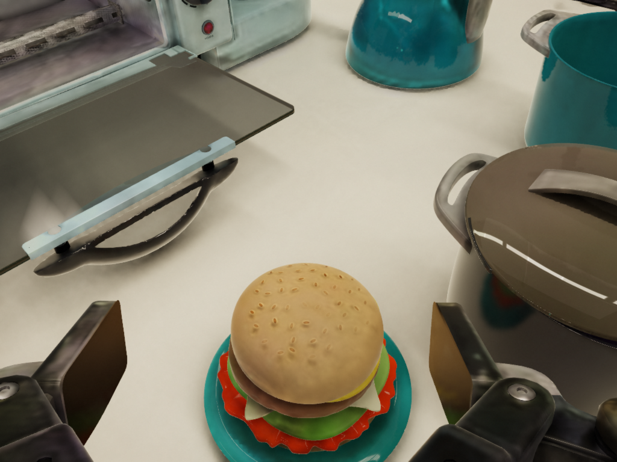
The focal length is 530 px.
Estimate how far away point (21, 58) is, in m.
0.441
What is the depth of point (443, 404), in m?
0.135
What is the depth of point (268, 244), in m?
0.339
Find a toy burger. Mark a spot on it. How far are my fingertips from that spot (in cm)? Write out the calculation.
Where the fingertips would meet: pixel (279, 309), depth ≈ 16.1 cm
Toy burger: pixel (309, 325), depth ≈ 21.0 cm
Forward = object depth − fingertip depth = 21.0 − 16.1 = 4.9 cm
Right of the fingertips ≈ 0.9 cm
Down from the fingertips ≈ 1.4 cm
Total distance = √(forward² + right² + down²) = √(4.9² + 0.9² + 1.4²) = 5.2 cm
